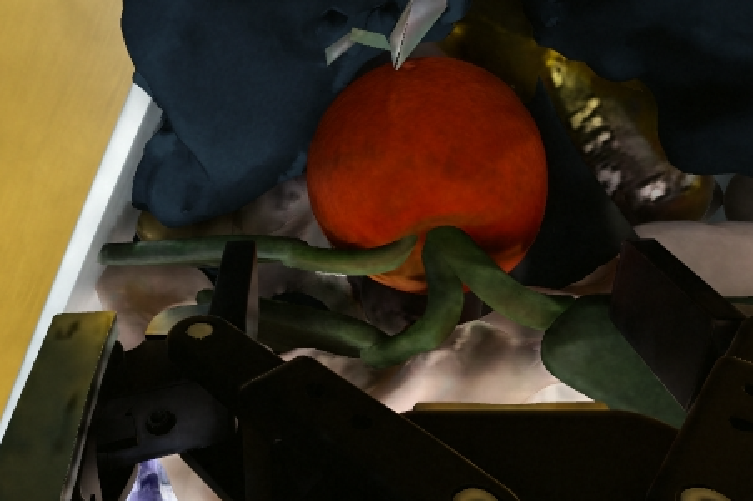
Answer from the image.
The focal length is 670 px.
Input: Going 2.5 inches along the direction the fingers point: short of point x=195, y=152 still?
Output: no
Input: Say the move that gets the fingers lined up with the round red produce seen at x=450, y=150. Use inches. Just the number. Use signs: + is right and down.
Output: (0, -1)
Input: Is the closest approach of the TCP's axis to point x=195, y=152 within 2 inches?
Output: no
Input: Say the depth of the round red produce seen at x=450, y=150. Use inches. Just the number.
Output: 7
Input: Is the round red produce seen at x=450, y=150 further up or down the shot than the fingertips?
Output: up
